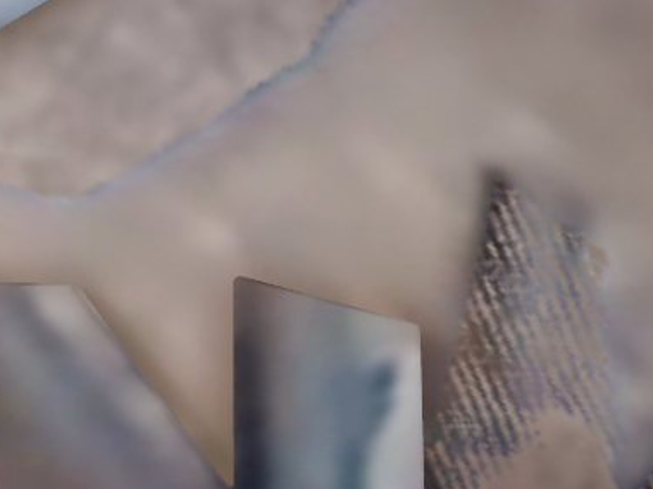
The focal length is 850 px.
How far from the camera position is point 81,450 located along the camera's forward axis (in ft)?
0.581

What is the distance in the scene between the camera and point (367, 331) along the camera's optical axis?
175mm

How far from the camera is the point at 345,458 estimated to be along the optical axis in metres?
0.176

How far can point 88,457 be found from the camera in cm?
17.7

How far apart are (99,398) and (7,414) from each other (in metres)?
0.019

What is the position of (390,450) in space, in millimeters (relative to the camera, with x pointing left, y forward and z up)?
(-13, 176, -42)

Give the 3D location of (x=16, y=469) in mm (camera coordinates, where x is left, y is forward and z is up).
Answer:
(63, 178, -46)

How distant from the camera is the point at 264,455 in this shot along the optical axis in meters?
0.176

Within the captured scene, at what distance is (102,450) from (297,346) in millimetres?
45

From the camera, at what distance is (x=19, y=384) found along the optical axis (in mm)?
177

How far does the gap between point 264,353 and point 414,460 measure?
0.038 metres

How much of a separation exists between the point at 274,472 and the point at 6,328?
2.45 inches

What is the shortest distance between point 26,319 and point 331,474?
0.229ft

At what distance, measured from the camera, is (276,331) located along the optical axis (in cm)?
17.5

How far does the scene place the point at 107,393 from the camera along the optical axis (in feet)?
0.579

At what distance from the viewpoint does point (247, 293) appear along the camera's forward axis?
0.175 m

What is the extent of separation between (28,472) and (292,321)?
6.2 centimetres

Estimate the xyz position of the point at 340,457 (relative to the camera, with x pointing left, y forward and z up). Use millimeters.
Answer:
(-3, 176, -44)
